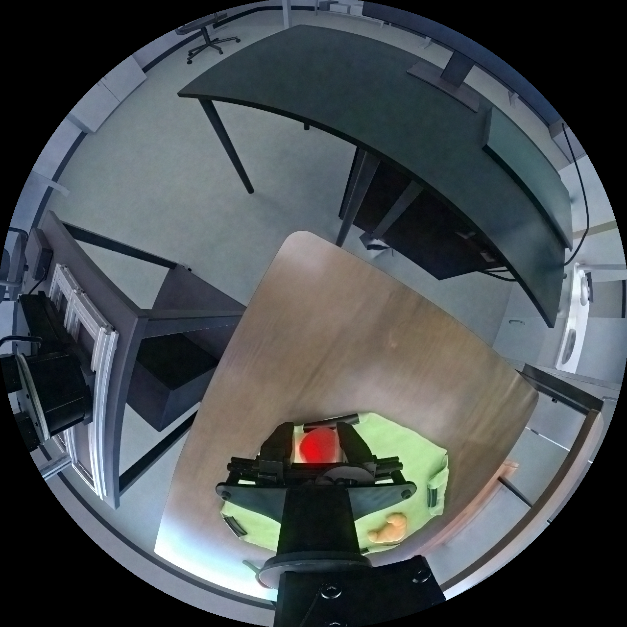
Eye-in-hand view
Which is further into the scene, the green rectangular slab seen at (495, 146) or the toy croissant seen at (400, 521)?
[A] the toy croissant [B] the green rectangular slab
[B]
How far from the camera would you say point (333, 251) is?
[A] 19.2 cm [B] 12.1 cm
[A]
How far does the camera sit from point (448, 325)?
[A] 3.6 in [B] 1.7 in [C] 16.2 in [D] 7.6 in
[D]
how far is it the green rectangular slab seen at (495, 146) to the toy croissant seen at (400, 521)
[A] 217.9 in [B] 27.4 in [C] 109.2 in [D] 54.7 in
[B]
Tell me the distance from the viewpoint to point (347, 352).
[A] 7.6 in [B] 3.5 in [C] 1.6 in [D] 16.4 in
[A]
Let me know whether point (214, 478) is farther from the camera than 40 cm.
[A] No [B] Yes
[A]
